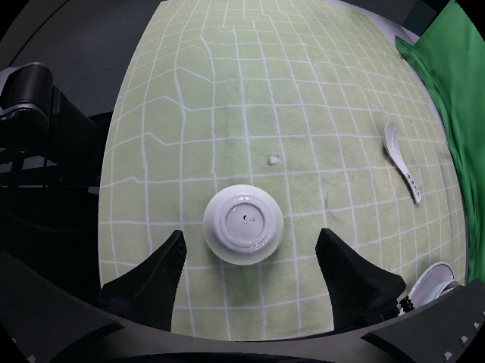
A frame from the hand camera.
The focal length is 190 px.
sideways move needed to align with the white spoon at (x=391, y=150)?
right by 21.2 cm
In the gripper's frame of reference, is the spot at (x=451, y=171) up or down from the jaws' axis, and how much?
up by 1.6 cm
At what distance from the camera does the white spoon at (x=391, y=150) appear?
22.3 cm
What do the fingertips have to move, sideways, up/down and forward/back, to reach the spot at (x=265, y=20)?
right by 4.0 cm; up by 25.9 cm; forward by 31.1 cm
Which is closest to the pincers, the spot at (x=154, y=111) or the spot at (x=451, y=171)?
the spot at (x=154, y=111)
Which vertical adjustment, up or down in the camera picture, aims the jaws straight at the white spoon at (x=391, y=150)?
up
